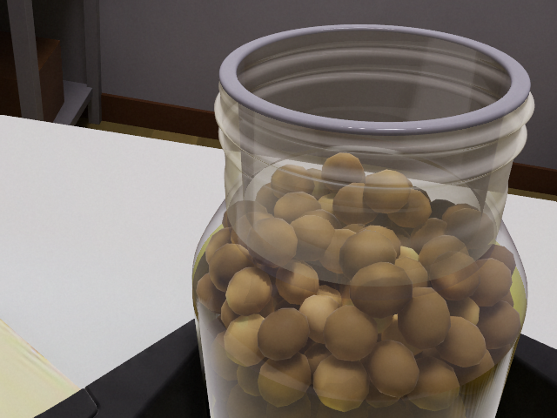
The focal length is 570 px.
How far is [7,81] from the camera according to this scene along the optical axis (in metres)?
1.140

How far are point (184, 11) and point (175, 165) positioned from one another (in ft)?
4.074

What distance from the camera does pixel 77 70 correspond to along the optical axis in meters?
1.485

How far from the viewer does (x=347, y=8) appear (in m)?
1.361

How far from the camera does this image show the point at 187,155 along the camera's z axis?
248 mm

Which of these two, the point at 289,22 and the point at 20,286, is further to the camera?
the point at 289,22

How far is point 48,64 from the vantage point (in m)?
1.235

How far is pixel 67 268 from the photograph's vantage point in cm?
18.7

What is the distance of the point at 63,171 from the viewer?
0.225m

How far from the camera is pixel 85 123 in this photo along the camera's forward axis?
1542 mm

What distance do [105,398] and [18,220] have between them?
0.486 feet

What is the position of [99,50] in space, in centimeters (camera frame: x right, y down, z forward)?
(-45.1, -39.9, 143.5)

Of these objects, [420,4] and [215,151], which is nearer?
[215,151]

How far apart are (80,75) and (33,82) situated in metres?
0.485

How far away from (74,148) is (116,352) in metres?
0.105

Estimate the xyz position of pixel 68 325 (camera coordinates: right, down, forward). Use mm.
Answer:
(-63, 35, 171)

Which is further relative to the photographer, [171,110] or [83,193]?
[171,110]
